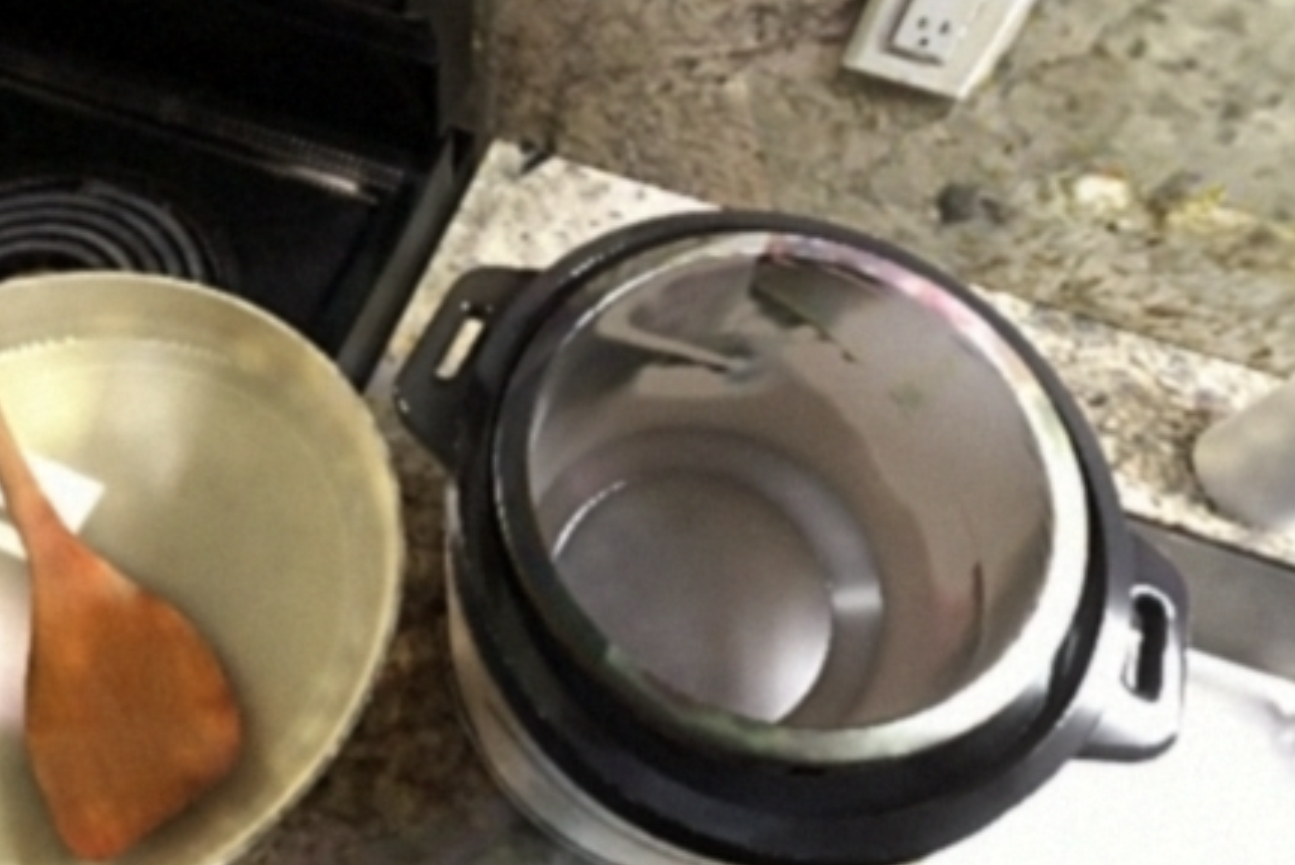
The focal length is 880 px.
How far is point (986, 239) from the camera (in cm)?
59.6
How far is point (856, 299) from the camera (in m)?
0.370
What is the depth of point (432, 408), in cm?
33.0
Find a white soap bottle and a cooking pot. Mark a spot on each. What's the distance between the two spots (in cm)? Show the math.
White soap bottle: pixel (1290, 438), depth ≈ 49.5 cm
Cooking pot: pixel (736, 486), depth ≈ 49.0 cm
Difference across the image ≈ 31.3 cm
Depth difference = 49.5 - 49.0 = 0.5 cm
Total distance = √(difference across the image² + depth difference²) = √(31.3² + 0.5²) = 31.3 cm
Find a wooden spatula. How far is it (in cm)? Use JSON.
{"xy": [121, 703], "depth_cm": 37.7}
